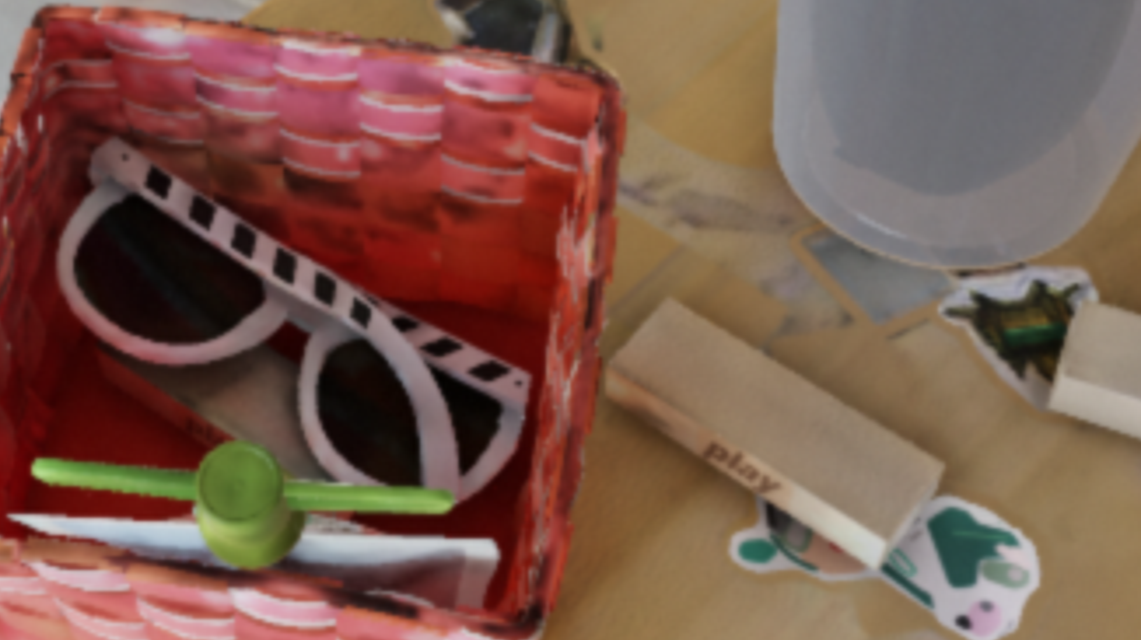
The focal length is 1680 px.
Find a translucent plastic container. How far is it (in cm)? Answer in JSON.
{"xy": [971, 54], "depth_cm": 35.4}
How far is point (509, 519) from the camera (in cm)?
38.4
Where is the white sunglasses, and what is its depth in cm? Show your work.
Pixel: (201, 302)
Opposite edges: (70, 217), (503, 467)
Span in the image = sqrt((503 - 70)**2 + (467 - 217)**2) = 500 px
Physical span ~ 11.6 cm
Depth = focal length * physical span / span in the image = 1680 * 11.6 / 500 = 39.0 cm
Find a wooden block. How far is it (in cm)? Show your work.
Pixel: (785, 414)
Opposite edges: (630, 337), (916, 520)
Span in the image = sqrt((916 - 630)**2 + (520 - 337)**2) = 340 px
Physical span ~ 7.5 cm
Depth = focal length * physical span / span in the image = 1680 * 7.5 / 340 = 37.1 cm
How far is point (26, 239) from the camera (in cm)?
39.2
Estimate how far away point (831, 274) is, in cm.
42.4
